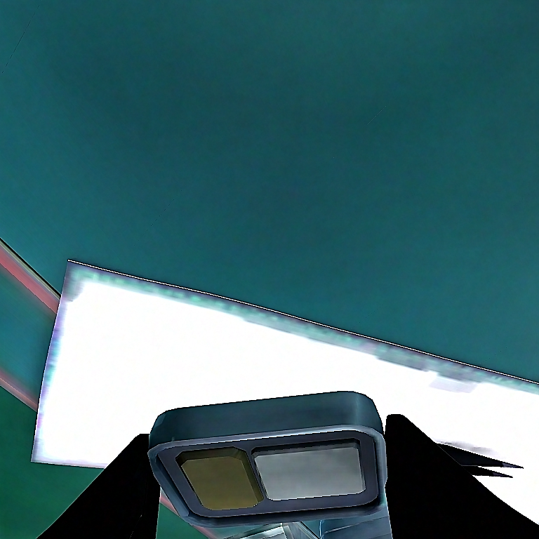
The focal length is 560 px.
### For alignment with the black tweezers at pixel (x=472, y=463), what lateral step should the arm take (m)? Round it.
0.08 m right

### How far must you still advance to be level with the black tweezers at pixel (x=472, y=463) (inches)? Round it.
3 in

